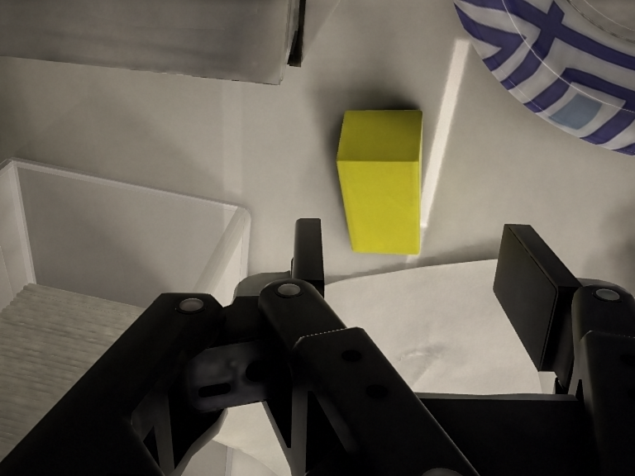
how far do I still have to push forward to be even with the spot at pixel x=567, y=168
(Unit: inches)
about 3 inches

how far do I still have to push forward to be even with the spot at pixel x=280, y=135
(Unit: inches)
about 4 inches

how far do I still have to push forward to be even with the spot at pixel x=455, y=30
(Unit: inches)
about 3 inches

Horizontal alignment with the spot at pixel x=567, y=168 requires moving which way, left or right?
right

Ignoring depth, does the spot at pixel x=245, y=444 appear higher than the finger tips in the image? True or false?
false

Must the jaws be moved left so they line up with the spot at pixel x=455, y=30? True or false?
false

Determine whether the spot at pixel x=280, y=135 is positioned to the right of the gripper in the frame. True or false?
false

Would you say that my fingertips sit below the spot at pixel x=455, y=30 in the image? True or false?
true

